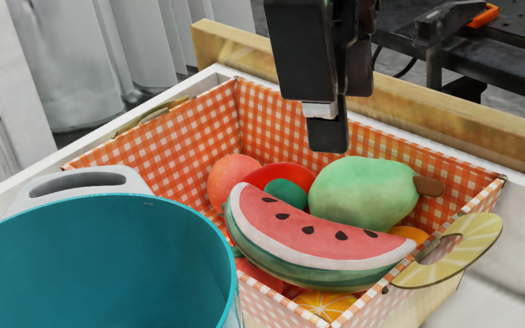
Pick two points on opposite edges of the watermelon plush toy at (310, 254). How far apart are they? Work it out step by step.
Physical size: about 4.8 cm
Opposite edges: (299, 286), (323, 219)
Apparent size = sqrt((323 - 299)^2 + (286 - 219)^2) = 71 px
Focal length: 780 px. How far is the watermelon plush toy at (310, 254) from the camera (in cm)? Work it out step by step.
Distance from the camera = focal length * physical size / apparent size = 780 * 4.8 / 71 = 52.7 cm
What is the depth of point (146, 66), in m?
2.35
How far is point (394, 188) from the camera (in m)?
0.53
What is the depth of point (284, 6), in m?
0.35
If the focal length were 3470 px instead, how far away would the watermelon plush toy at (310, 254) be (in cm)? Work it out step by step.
Distance from the camera = focal length * physical size / apparent size = 3470 * 4.8 / 71 = 234.6 cm
